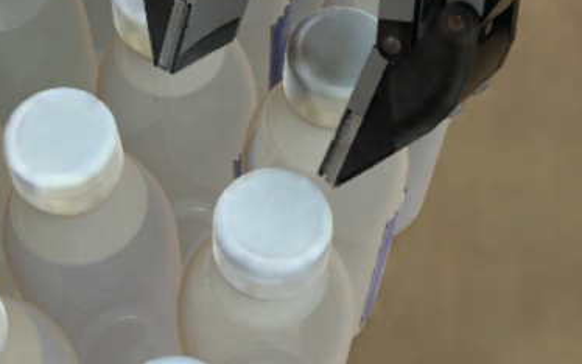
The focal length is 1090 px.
[request] Which has more distance from the camera: the point at x=349, y=145 or the point at x=364, y=339?
[reply] point at x=364, y=339
[request] In the actual world, the point at x=269, y=78 is how far from the point at x=315, y=61? [meters]
[reply] 0.130
[request] Estimate how far from the lens the point at x=315, y=61 is. [meters]
[reply] 0.310
[request] Which of these two is further from the camera: the point at x=332, y=112, the point at x=453, y=301?
[reply] point at x=453, y=301
[request] Depth-wise, the point at x=269, y=78 or the point at x=564, y=254: which comes first?
[reply] point at x=269, y=78
